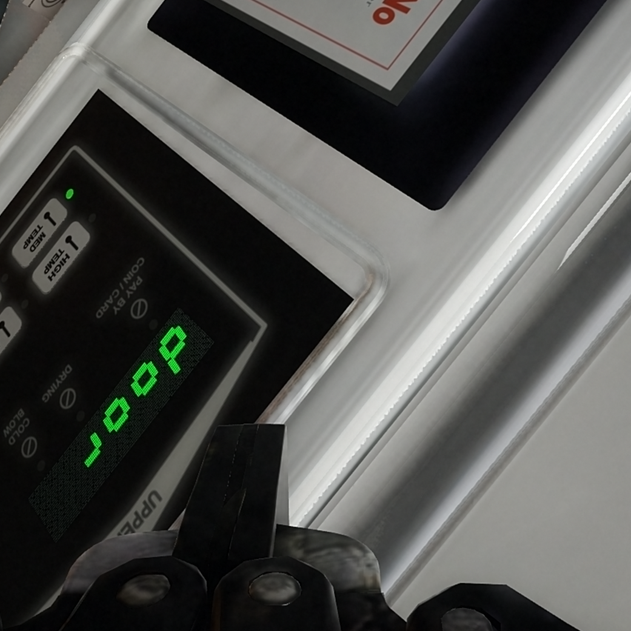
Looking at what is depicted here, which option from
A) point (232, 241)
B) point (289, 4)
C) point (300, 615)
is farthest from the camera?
point (289, 4)

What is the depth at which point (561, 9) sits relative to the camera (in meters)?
0.188

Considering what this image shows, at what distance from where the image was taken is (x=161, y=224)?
227mm

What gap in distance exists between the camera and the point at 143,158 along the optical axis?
0.790 ft

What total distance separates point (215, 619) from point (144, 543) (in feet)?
0.078

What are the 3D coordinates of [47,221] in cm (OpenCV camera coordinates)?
(-8.5, -3.0, 25.2)

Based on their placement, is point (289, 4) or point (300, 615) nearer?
point (300, 615)

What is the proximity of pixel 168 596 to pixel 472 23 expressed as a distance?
0.169 meters

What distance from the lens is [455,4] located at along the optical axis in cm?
20.3

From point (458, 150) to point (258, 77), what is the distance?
0.235ft

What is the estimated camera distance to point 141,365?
0.212 m

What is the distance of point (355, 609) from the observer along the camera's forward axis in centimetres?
8.1

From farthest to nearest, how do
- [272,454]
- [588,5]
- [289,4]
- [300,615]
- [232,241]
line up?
[289,4]
[232,241]
[588,5]
[272,454]
[300,615]

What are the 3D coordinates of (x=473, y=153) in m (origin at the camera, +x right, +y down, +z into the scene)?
(0.038, -0.038, 0.186)

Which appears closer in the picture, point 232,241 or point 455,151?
point 455,151

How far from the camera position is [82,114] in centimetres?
26.3

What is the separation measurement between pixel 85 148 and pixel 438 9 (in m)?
0.121

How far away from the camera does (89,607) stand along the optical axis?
0.074 m

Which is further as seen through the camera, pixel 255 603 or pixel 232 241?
pixel 232 241

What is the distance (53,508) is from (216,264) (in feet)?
0.257

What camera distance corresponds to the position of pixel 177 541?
0.089 m

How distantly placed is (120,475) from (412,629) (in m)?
0.146

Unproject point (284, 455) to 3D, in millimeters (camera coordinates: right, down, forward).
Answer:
(-4, 20, 114)
